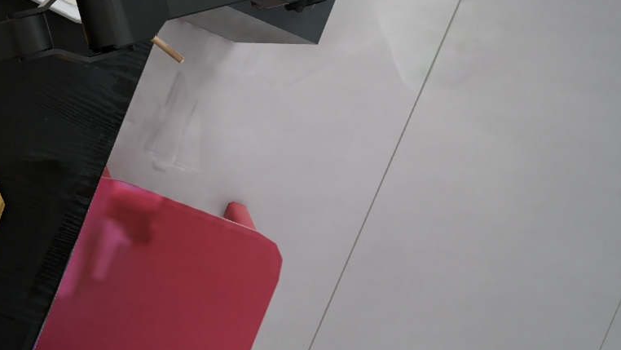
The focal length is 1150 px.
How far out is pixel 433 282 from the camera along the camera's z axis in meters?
2.353

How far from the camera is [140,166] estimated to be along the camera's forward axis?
7.216 feet

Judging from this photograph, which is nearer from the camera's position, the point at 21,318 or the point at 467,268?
the point at 21,318

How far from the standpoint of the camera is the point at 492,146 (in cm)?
234.8

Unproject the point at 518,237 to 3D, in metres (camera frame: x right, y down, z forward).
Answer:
(0.434, 0.129, 2.383)

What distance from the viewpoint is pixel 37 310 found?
4.801 feet

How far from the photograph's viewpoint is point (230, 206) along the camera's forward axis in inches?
86.67

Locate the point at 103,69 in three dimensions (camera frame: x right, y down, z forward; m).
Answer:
(-0.260, -0.132, 1.447)

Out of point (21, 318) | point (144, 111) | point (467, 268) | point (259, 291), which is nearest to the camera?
point (21, 318)

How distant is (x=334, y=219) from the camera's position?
2293 mm

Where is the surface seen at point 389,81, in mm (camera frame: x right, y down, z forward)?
(157, -185, 2286)

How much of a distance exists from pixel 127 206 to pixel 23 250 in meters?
0.334

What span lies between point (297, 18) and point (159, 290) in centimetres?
53.7

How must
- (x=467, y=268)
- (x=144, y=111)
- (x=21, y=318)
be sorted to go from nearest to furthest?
(x=21, y=318)
(x=144, y=111)
(x=467, y=268)

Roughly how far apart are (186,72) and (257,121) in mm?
168

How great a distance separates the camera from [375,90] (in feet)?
7.486

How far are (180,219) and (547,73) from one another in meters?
0.934

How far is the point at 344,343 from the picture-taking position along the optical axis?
2327 millimetres

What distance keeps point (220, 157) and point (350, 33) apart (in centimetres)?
35.1

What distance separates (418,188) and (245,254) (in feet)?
1.989

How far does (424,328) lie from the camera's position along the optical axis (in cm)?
236.0

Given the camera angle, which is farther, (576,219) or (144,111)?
(576,219)

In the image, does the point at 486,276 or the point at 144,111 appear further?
the point at 486,276
